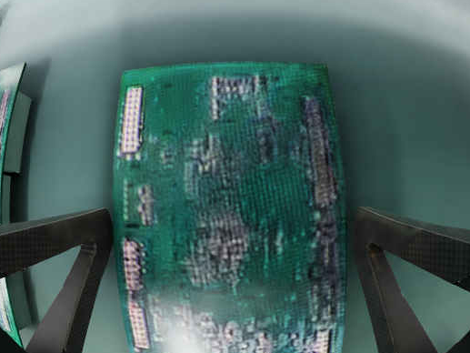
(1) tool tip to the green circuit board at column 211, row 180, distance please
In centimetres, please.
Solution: 1.7 cm
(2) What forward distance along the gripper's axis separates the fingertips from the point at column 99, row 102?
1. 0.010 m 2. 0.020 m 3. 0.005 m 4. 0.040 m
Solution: 4
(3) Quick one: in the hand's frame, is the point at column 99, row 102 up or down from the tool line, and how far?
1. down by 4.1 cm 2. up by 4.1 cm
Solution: 2
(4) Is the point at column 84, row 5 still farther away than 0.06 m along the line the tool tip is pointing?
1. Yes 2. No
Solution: 1
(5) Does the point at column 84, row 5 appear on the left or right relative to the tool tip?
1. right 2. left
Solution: 2
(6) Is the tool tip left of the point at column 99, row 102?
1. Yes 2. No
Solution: 2
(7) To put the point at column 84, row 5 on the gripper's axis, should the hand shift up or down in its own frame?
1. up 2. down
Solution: 1
